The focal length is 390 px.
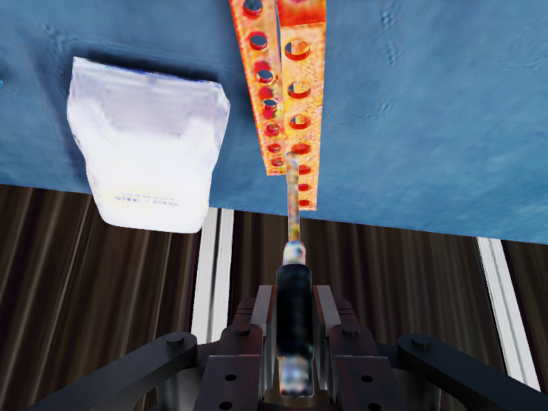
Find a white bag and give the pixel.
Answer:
[144, 155]

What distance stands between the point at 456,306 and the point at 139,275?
22.32 inches

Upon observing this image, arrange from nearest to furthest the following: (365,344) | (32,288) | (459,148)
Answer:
(365,344) → (459,148) → (32,288)

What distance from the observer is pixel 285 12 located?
16.8 cm

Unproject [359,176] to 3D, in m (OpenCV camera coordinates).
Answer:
(0.098, -0.033, 0.445)

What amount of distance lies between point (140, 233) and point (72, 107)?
321 millimetres

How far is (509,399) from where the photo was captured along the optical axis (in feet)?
0.269

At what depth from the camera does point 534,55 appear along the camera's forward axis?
11.20 inches

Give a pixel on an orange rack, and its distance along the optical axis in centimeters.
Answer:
(296, 29), 16.6 centimeters

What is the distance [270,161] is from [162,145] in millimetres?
87

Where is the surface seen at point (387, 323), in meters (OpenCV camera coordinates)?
(0.190, 0.197, 0.647)

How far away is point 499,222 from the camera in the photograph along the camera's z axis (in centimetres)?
54.7

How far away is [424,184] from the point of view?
45.7 cm

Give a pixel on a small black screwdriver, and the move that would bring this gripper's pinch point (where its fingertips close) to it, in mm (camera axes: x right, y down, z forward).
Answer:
[290, 350], offset (-2, 11, -6)

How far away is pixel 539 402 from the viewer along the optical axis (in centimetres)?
8.1

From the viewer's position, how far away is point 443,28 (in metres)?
0.266

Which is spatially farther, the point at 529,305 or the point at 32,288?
the point at 529,305

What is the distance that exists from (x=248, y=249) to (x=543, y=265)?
704mm

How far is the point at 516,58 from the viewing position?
28.8 centimetres

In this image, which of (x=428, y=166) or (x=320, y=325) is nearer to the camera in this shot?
(x=320, y=325)
